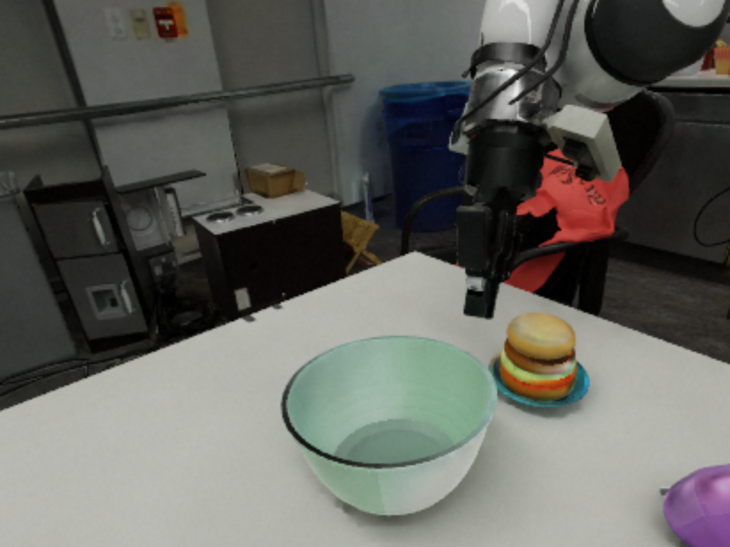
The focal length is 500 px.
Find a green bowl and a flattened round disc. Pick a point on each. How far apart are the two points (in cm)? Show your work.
Green bowl: at (365, 436), depth ≈ 44.7 cm
Flattened round disc: at (517, 373), depth ≈ 46.5 cm
Offset across the image ≈ 15.2 cm
Depth offset = 46.5 − 44.7 = 1.8 cm
Distance = √(offset across the image² + depth offset²) = √(15.2² + 1.8²) = 15.3 cm
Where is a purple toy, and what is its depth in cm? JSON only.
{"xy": [727, 501], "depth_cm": 30.2}
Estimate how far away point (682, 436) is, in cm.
42.7
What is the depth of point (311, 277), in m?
2.389
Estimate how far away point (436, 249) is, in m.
1.646
